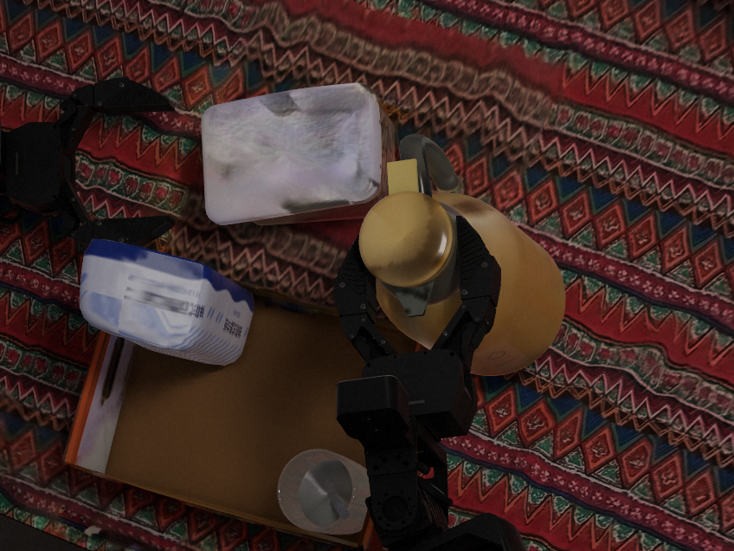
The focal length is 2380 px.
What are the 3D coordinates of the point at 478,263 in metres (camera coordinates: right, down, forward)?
(0.089, -0.009, 1.907)

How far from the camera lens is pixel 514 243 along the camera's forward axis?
6.594 feet

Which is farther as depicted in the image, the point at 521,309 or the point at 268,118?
the point at 268,118

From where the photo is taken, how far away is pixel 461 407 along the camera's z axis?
6.130ft

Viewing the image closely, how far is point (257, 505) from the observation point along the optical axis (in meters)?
2.287

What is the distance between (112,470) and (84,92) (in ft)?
1.218

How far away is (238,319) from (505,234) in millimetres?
361

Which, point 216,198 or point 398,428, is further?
point 216,198

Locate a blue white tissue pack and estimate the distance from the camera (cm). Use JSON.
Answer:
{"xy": [205, 305], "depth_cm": 212.7}

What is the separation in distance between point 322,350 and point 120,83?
0.322m

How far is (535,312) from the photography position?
2.078 m

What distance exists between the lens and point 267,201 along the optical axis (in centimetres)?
221.4

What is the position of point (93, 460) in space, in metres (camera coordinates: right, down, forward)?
(-0.266, 0.180, 2.314)

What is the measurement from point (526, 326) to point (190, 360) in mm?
406

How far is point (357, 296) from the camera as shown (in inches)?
75.87

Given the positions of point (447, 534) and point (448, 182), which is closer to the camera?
point (447, 534)

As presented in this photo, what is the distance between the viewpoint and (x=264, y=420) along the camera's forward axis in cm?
230.0

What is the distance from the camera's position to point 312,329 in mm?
2302
